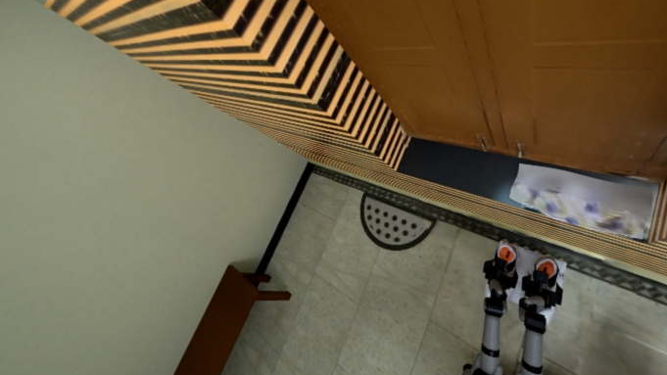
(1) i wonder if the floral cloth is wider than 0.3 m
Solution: no
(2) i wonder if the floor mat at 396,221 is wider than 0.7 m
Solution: no
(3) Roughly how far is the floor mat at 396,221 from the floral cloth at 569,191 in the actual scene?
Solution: 1.20 m
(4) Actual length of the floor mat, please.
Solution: 0.54 m
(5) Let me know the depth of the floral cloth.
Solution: 1.02 m
